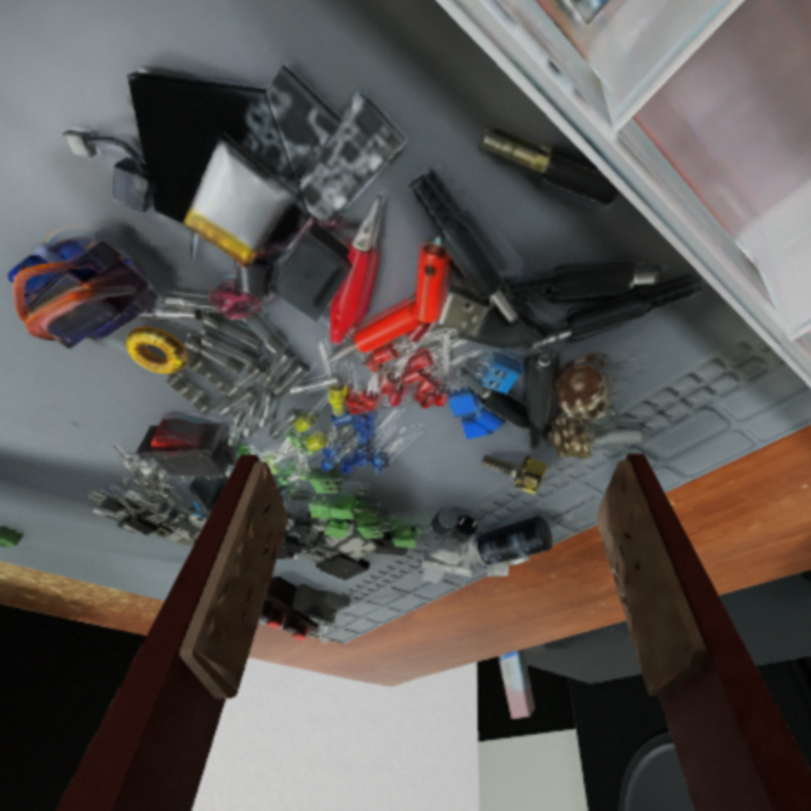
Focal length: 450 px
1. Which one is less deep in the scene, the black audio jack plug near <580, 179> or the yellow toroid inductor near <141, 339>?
The black audio jack plug
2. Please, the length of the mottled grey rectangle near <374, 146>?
Approx. 3.0cm
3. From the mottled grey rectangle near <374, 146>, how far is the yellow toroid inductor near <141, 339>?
Approx. 10.5cm
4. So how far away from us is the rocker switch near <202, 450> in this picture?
Approx. 18.7cm
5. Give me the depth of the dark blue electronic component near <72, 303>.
Approx. 12.6cm
